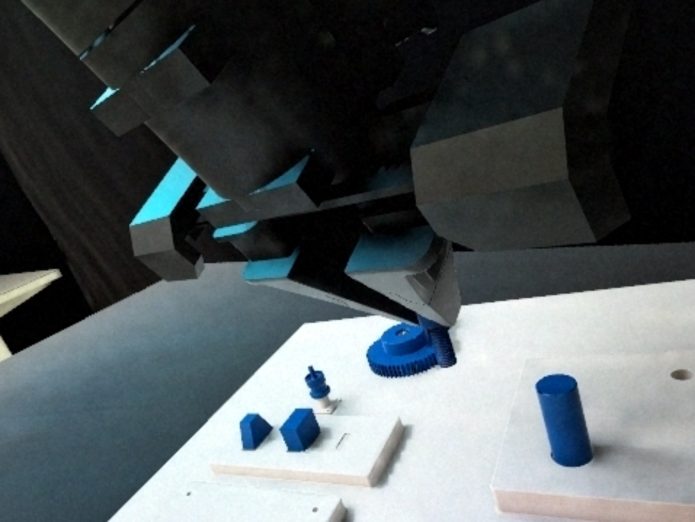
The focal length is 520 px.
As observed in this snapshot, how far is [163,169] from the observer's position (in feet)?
5.632

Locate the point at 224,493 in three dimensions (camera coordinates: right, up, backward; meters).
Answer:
(-0.070, -0.131, -0.281)

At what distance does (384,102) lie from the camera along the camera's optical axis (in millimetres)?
1022

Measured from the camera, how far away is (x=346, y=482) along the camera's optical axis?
0.878ft

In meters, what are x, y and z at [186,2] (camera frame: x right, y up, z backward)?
(-0.036, 0.057, -0.116)

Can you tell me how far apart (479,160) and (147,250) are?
146mm

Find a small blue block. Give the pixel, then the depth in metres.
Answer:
(249, 432), 0.315 metres

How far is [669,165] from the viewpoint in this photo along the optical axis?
782 mm

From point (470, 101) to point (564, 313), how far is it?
29.1 centimetres

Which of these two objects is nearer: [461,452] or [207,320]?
[461,452]

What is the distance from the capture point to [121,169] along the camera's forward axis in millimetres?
1922

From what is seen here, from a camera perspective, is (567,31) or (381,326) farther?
(381,326)

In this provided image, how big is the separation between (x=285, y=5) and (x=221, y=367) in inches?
16.45

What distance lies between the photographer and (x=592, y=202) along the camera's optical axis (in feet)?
0.339

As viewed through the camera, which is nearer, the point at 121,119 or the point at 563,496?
the point at 121,119

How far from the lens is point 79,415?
19.70 inches

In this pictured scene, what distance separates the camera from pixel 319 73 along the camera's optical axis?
138 millimetres

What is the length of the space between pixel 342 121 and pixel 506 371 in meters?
0.233
